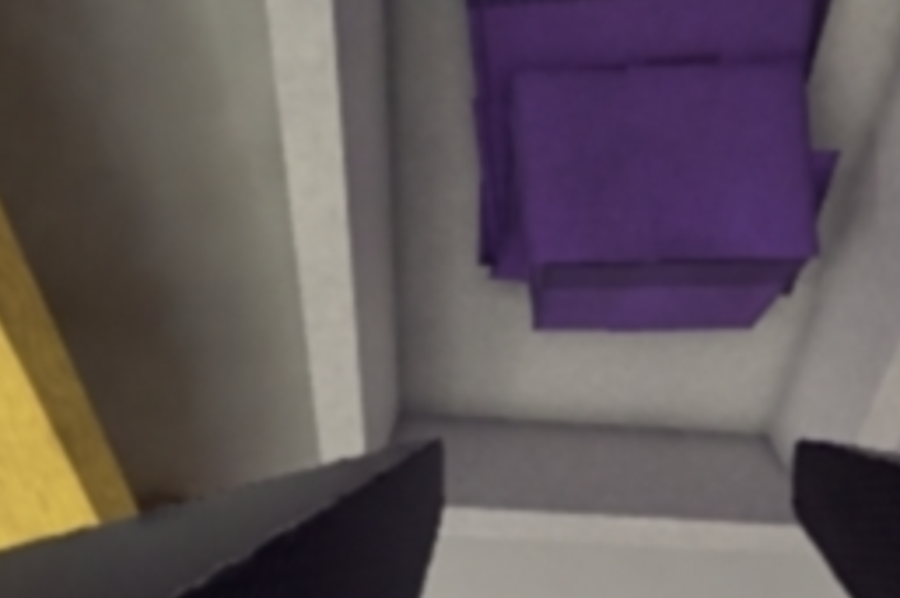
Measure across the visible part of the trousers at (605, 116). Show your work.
Physical span: about 15.2 cm
Opposite edges: (472, 125), (808, 104)
Span in the image = sqrt((808 - 472)^2 + (125 - 104)^2) = 337 px
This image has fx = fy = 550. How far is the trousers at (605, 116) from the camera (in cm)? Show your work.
Depth = focal length * physical span / span in the image = 550 * 15.2 / 337 = 24.8 cm
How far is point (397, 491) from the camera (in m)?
0.062
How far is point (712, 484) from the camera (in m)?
0.317
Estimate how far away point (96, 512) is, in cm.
25.2
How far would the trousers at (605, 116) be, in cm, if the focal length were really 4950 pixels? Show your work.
Depth = focal length * physical span / span in the image = 4950 * 15.2 / 337 = 223.3 cm
